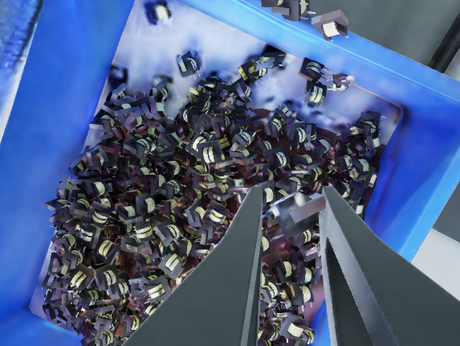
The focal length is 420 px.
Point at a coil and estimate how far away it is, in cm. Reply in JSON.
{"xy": [290, 211], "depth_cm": 11.7}
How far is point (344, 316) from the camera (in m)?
0.107
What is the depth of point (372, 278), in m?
0.076
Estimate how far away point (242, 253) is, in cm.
8.4
